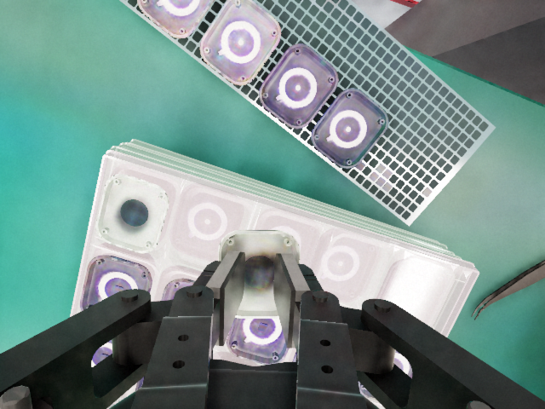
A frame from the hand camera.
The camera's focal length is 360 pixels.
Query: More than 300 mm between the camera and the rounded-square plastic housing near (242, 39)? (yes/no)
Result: no
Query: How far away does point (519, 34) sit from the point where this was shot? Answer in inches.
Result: 12.2 in
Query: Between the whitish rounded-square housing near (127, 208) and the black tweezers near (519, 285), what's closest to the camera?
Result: the whitish rounded-square housing
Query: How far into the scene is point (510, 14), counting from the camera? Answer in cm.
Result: 31.8 cm
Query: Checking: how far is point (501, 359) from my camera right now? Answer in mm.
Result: 273 mm
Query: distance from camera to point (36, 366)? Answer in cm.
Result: 7.7 cm
